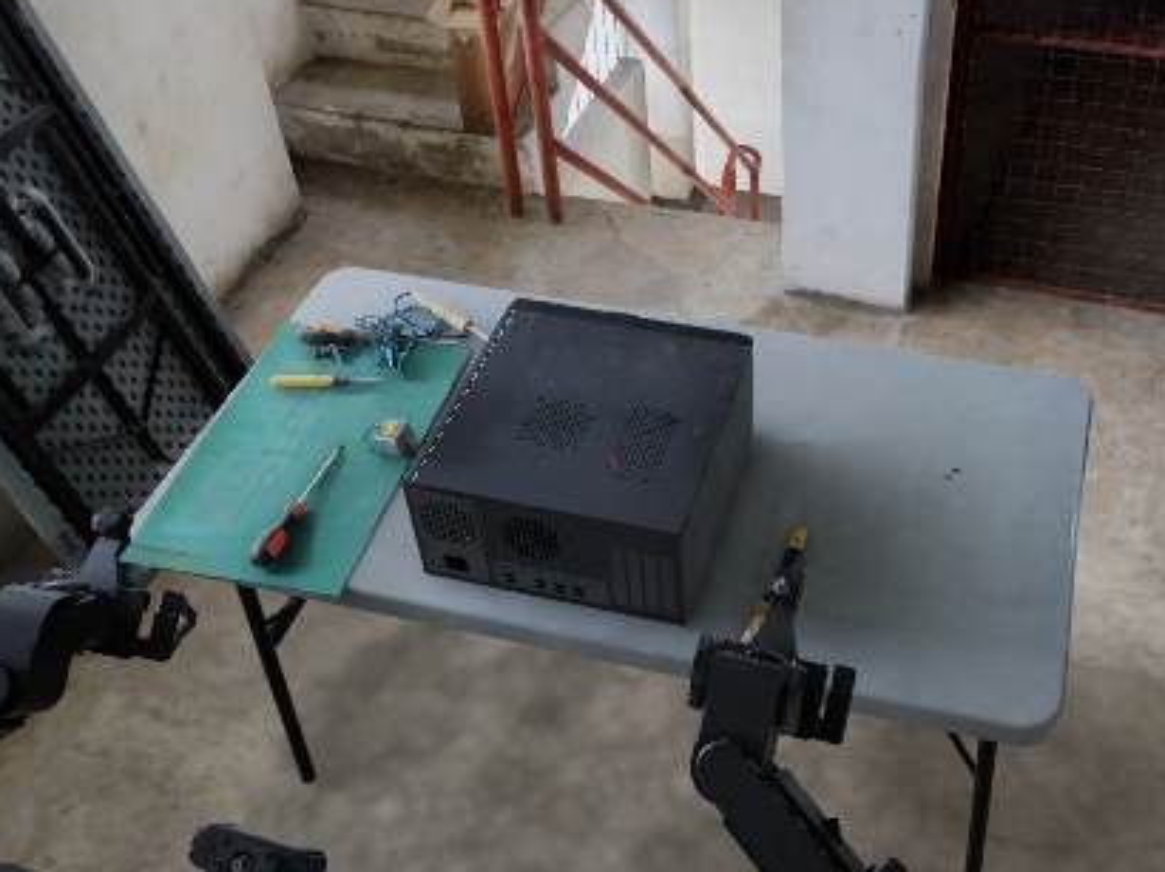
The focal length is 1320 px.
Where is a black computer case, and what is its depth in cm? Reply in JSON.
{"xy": [606, 487], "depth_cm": 155.5}
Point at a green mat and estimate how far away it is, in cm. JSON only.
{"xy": [186, 532], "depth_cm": 172.2}
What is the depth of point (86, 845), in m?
2.154
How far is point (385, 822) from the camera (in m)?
2.184
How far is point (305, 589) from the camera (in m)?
1.651
